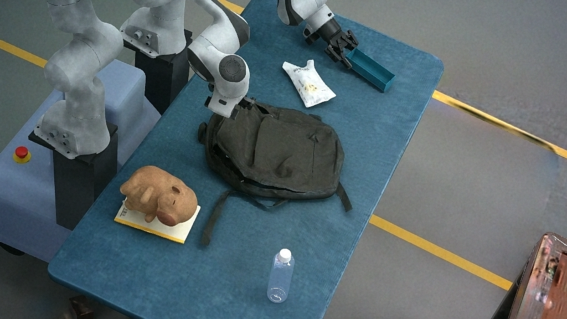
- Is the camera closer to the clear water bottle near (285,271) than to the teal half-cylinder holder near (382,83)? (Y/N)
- Y
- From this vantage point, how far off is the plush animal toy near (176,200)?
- Roughly 2.53 m from the viewpoint.
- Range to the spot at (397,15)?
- Approximately 4.65 m.
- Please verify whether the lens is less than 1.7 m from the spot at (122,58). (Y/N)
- N
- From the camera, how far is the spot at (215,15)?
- The depth is 2.40 m.
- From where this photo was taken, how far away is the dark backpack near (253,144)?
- The camera is 2.84 m from the dark backpack near (253,144).
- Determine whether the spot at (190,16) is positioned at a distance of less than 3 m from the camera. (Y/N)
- N
